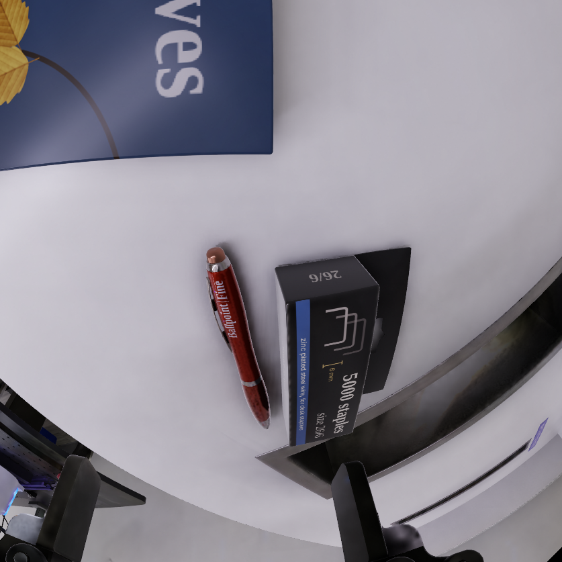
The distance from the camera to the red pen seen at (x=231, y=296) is fourteen centimetres.
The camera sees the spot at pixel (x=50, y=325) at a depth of fourteen centimetres.
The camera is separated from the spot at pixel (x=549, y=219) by seventeen centimetres.
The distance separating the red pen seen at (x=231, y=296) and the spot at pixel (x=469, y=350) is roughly nineteen centimetres.
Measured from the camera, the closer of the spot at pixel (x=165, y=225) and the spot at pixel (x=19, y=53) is the spot at pixel (x=19, y=53).
